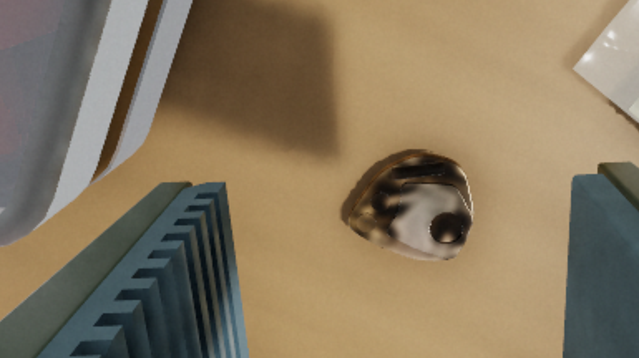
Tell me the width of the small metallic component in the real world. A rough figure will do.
2cm
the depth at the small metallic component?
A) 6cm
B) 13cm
B) 13cm
